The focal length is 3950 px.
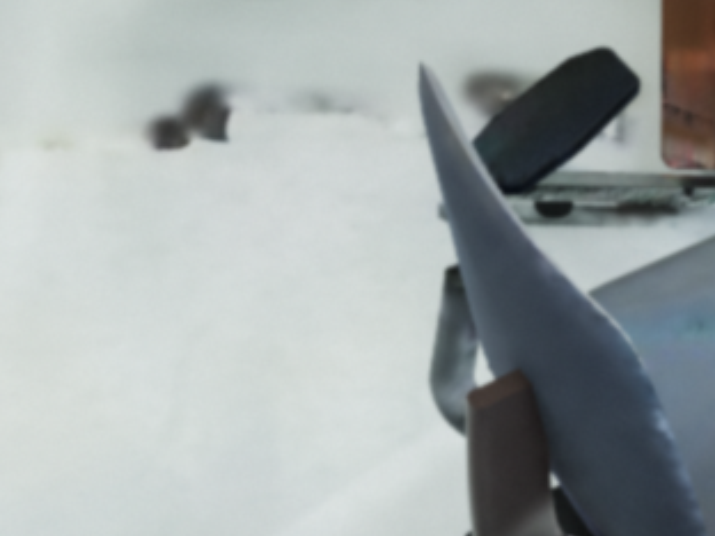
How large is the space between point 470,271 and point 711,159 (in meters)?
1.126

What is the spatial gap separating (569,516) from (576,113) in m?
0.429

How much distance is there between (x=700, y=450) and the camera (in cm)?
415.0

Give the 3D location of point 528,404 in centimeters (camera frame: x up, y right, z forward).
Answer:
(-13.4, 16.7, 386.8)

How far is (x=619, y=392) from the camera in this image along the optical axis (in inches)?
144.34

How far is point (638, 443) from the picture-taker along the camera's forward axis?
12.217 ft

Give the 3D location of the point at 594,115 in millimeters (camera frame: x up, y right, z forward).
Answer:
(159, 248, 4117)

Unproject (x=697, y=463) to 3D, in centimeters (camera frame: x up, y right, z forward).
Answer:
(-20.6, 35.7, 413.9)

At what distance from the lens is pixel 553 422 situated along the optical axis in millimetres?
3864

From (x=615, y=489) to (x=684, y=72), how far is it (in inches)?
49.86

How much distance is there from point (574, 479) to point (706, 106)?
3.723 ft

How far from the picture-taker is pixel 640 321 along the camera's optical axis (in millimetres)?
4252

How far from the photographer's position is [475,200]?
371.0 cm

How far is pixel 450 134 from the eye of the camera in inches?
146.98

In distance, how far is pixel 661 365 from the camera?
4.216m

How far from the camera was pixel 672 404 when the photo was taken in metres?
4.186
